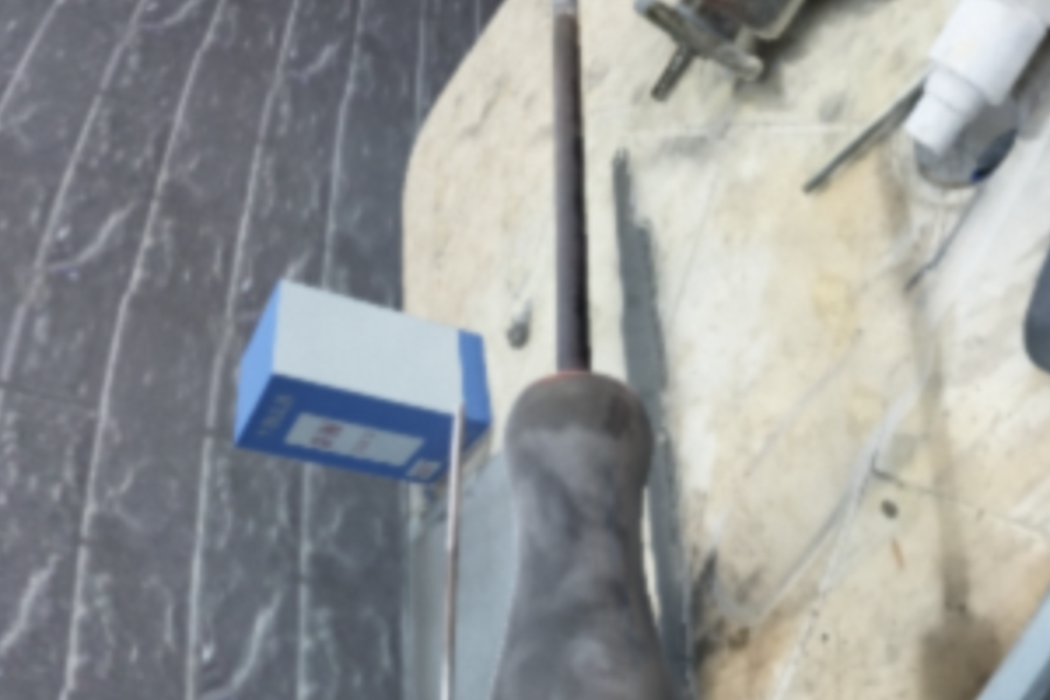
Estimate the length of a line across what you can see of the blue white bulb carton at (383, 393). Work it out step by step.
Actual size ≈ 14.7 cm
Endpoints: (242, 358), (492, 421)
Apparent size = √((492 − 242)² + (421 − 358)²) = 258 px
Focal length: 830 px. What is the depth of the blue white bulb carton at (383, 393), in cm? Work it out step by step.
Depth = focal length × actual size / apparent size = 830 × 14.7 / 258 = 47.3 cm
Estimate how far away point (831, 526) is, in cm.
25.5
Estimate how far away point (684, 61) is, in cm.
32.4
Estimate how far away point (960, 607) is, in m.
0.208
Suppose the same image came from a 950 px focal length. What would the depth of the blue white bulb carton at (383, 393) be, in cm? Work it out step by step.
Depth = focal length × actual size / apparent size = 950 × 14.7 / 258 = 54.1 cm
